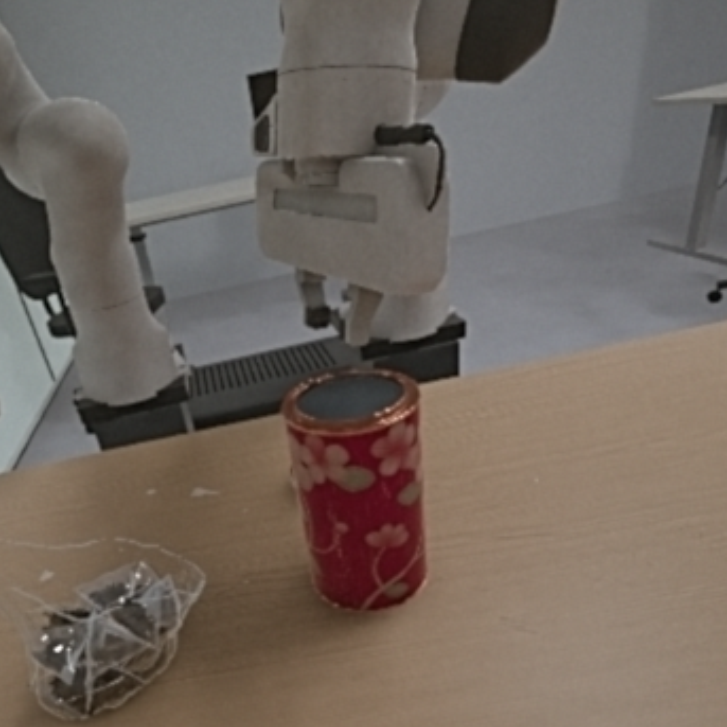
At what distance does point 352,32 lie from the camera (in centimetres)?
39.3

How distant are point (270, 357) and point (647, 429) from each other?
77.1cm

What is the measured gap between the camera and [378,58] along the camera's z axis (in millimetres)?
398

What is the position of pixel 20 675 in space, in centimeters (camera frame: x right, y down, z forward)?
(-28.5, 25.8, 41.6)

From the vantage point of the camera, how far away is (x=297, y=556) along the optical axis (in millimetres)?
538

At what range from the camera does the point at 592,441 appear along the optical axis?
2.243ft

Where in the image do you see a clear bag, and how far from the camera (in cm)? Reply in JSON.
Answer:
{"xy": [1, 579], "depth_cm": 37.7}

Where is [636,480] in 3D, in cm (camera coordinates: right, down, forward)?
(25.5, 12.1, 61.2)

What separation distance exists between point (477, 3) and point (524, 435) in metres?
0.414

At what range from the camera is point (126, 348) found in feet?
2.790

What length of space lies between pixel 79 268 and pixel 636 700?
0.782m

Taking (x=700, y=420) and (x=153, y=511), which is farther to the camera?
(x=700, y=420)

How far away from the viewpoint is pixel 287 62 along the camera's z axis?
409mm

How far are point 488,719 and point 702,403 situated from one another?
49.5 cm

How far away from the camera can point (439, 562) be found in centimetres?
51.8

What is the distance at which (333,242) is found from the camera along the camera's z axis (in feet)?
1.427
